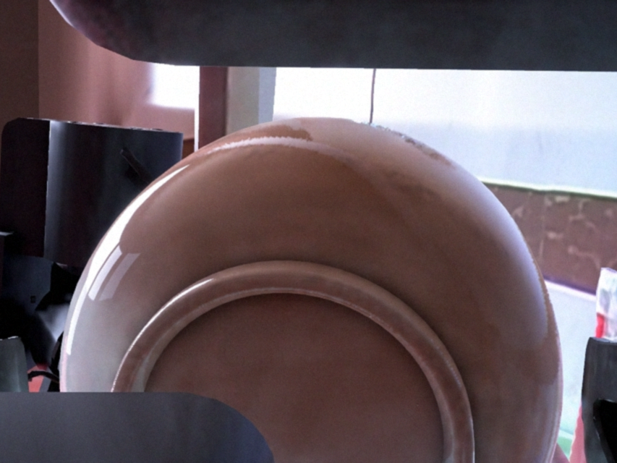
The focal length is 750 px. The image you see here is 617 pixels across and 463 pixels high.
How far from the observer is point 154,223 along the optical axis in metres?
0.14

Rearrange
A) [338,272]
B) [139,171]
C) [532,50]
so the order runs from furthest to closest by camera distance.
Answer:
[139,171] → [338,272] → [532,50]

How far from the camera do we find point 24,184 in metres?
0.32

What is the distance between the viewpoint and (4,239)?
312mm

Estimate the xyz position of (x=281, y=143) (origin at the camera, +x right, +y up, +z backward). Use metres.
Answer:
(-0.005, 0.017, -0.148)

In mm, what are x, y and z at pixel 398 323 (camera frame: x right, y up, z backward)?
(16, -16, -129)

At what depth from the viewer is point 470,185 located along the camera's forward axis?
0.514 ft

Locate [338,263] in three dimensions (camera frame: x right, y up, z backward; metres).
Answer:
(0.005, -0.006, -0.134)

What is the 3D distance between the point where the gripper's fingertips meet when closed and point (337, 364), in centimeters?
1.4

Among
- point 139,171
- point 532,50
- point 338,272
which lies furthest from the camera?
point 139,171

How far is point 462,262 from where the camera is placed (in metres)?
0.14

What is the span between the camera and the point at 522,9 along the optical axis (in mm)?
29

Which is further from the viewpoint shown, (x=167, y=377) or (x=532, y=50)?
(x=167, y=377)

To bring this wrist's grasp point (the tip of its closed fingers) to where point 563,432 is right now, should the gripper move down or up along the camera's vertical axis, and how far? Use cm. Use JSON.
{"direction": "down", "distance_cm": 17.1}

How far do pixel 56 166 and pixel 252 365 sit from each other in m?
0.20

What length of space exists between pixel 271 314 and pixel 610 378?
0.06m

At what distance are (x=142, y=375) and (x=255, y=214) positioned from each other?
0.121 feet

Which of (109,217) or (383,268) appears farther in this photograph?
(109,217)

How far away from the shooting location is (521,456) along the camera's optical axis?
14.2cm

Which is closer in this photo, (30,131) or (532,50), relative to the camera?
(532,50)

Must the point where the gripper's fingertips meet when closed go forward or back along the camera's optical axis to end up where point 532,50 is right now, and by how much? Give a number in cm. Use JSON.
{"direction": "back", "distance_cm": 9.2}

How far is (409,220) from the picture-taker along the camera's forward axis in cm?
13.6

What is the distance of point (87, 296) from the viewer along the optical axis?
0.15 m

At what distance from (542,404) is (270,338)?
2.12 inches

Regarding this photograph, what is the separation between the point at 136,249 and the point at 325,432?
0.164ft

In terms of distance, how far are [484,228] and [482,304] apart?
16 millimetres

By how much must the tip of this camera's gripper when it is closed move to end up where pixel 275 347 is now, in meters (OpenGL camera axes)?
(-0.005, 0.003, -0.013)
